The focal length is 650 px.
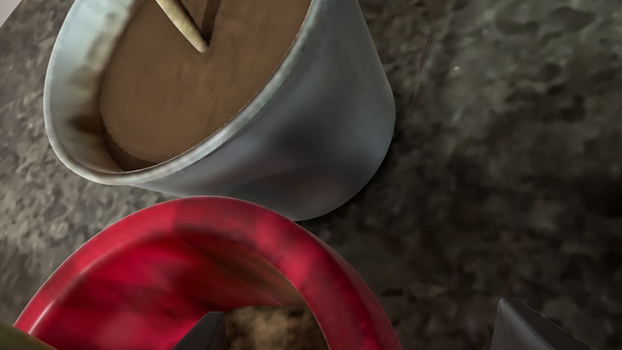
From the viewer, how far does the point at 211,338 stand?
0.327 ft

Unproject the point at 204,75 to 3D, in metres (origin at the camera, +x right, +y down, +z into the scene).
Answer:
(-0.044, -0.041, 0.265)

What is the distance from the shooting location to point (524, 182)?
0.876ft

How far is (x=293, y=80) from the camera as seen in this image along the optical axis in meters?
0.215

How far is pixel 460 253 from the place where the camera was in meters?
0.269

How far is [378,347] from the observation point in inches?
5.52

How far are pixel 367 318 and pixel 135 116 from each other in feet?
0.557

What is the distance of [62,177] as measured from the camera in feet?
1.440

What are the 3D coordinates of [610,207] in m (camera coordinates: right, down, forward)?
(0.114, 0.012, 0.245)

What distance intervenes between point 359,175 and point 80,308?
13.6 cm

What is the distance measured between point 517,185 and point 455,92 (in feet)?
0.190

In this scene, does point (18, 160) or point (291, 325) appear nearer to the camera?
point (291, 325)

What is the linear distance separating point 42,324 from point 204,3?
15.2 centimetres

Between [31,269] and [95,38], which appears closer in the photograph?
[95,38]

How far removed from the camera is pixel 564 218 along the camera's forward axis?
0.253 m

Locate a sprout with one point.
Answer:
(199, 41)

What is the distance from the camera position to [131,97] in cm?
28.4

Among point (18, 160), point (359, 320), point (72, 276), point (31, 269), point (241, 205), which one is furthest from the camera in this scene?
point (18, 160)
